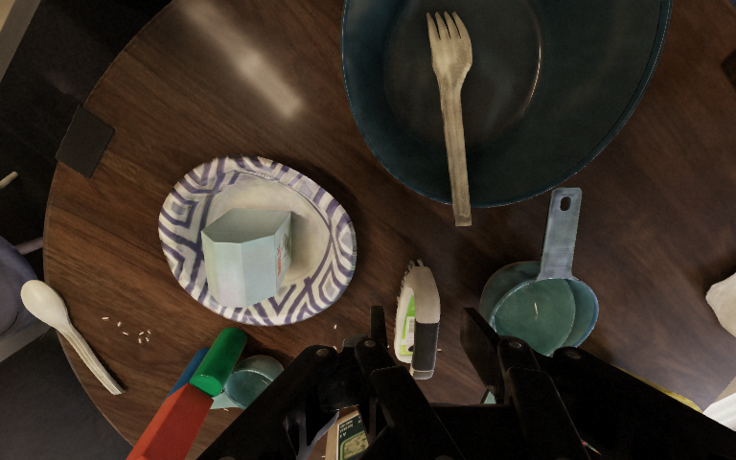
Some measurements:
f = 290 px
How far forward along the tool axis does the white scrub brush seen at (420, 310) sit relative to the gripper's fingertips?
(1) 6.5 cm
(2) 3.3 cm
(1)
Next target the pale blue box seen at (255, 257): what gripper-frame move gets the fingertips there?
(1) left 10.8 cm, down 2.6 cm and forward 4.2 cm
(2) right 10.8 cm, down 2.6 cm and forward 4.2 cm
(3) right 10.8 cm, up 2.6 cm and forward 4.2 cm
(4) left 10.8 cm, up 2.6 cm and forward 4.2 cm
(4)
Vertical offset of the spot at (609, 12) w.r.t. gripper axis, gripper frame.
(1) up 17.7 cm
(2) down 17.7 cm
(1)
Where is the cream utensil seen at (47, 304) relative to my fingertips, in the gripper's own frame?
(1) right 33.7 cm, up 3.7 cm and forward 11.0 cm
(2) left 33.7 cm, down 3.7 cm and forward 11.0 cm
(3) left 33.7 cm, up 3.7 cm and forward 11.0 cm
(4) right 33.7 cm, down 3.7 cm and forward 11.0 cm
(2)
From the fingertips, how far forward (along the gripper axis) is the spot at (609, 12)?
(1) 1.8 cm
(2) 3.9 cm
(2)
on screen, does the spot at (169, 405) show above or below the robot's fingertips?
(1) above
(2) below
(2)
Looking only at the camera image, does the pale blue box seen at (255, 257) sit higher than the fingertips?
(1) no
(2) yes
(2)
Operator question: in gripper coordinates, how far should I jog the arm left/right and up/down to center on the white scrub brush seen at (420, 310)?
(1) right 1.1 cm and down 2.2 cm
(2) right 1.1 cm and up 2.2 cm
(1)
